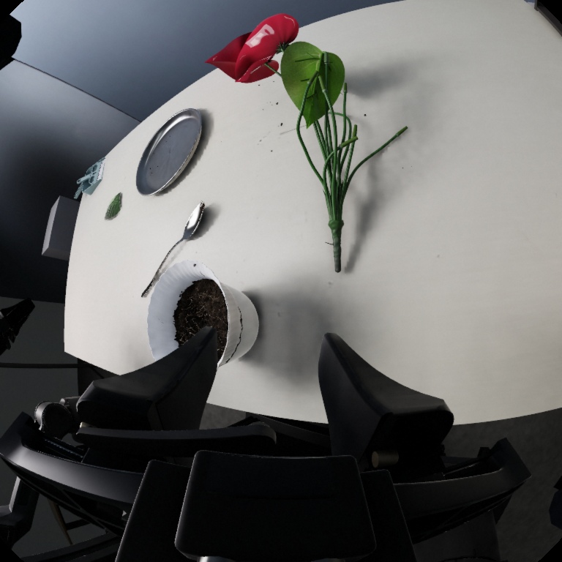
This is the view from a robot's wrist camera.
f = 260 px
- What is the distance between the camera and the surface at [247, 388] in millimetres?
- about 290 mm
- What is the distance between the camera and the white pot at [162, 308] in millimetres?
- about 274 mm
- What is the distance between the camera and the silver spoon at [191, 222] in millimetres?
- about 374 mm
